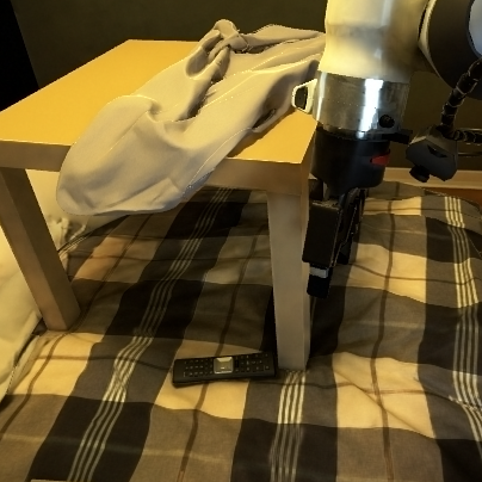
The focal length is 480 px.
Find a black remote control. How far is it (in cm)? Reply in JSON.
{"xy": [191, 365], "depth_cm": 86.4}
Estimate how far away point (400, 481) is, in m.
0.68
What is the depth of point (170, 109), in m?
0.71
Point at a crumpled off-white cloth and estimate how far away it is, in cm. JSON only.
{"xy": [137, 146], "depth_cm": 66.5}
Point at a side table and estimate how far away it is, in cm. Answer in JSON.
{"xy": [49, 136], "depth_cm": 73.5}
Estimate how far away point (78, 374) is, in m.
0.87
